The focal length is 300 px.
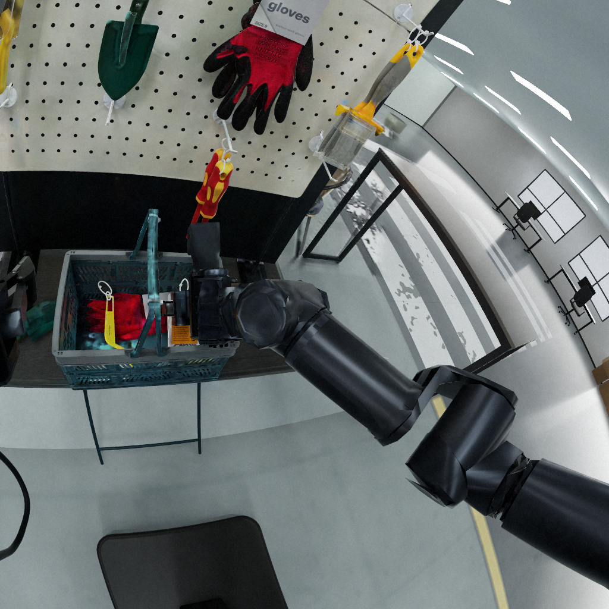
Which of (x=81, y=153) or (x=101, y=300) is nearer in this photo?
(x=81, y=153)

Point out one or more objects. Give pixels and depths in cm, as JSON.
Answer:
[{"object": "green trowel", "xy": [131, 60], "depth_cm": 21.8}, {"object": "blue grey basket", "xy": [152, 368], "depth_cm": 46.9}]

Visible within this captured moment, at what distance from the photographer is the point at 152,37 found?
8.14 inches

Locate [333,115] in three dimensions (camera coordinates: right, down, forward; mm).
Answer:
(50, -327, 458)

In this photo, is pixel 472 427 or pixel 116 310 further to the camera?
pixel 116 310

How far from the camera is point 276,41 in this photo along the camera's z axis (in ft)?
0.88

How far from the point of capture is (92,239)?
56.7 cm

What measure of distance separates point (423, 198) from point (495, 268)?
48.8 cm

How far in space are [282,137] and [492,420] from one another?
510 millimetres

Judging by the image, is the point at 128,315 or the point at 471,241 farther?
the point at 471,241

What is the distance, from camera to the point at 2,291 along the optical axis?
120 mm

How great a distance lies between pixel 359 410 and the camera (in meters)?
0.30

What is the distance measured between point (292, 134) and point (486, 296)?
0.94 metres

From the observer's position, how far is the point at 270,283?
0.31m

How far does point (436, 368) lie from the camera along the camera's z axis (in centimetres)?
31.7

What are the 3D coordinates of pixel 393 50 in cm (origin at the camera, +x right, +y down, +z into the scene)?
(14.5, -41.4, 36.2)

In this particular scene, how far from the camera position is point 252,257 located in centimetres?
81.0

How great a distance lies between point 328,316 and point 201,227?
237 mm
